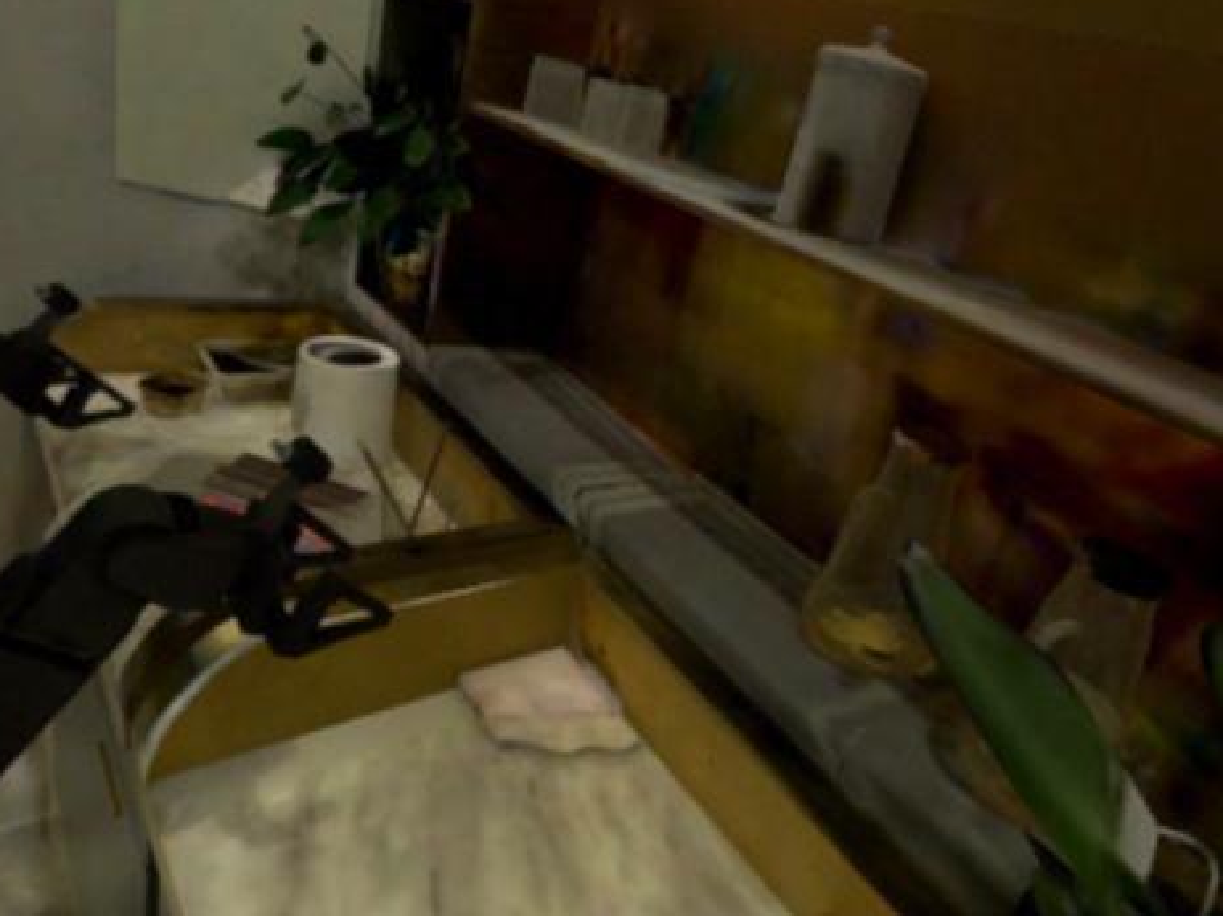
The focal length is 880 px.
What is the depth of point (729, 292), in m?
1.106
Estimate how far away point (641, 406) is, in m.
1.252
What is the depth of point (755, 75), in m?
1.052
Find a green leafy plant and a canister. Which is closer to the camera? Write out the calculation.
Green leafy plant: at (401, 223), depth ≈ 142.9 cm
Canister: at (861, 120), depth ≈ 81.9 cm
Comparison: 81.9 < 142.9
Closer to the camera: canister
